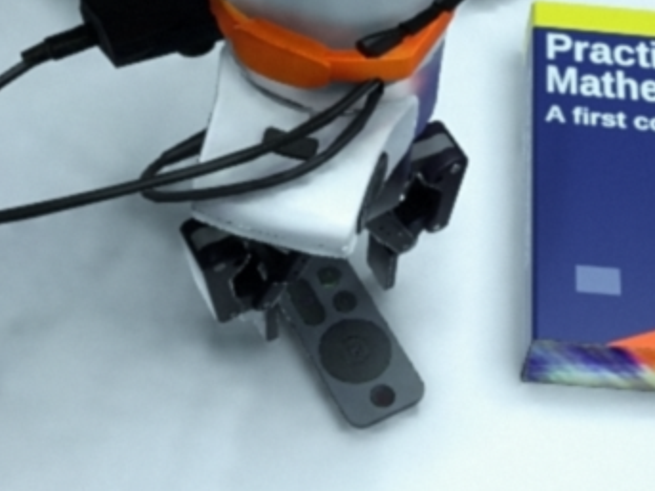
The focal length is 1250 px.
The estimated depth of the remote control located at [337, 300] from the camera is 67.4 cm.
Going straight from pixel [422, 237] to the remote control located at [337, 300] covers 7.0 cm.
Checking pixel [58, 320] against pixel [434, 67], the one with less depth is pixel [434, 67].
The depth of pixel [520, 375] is 66.2 cm.
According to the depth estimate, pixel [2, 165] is 73.3 cm from the camera.
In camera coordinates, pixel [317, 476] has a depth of 62.9 cm.
